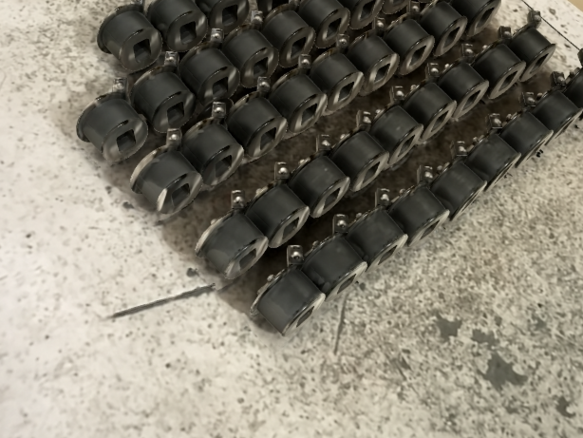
Compared with the spot at [377, 59], is the black coil at [327, 266] closer to the camera? Reply YES or NO.
YES
How far is the spot at [304, 67] away from the black coil at [327, 266]?
124 millimetres
Depth to the spot at [345, 9], please.
388 millimetres
What's the depth to the spot at [304, 67]?
363 millimetres
What depth would a depth sensor at the camera report for the spot at [153, 49]?
380 millimetres
Can you tell if the spot at [451, 183] is closer to the camera than the spot at [541, 47]? Reply YES or NO.
YES
